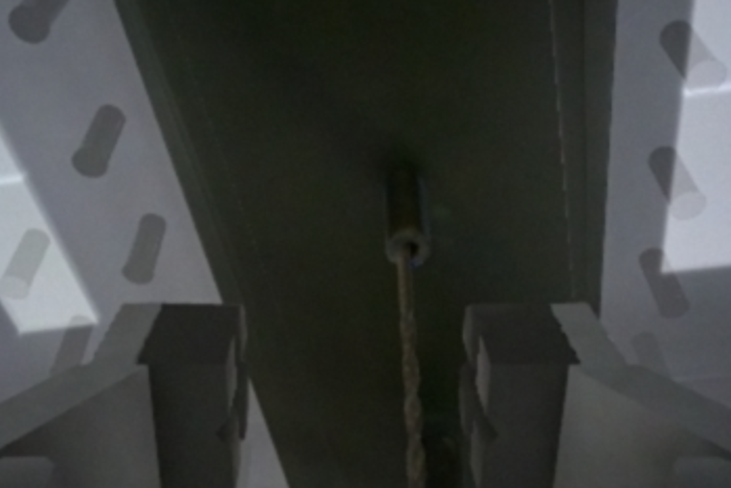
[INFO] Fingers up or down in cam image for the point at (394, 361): down
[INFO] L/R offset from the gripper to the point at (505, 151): 1 inch to the right
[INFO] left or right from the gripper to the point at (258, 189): left
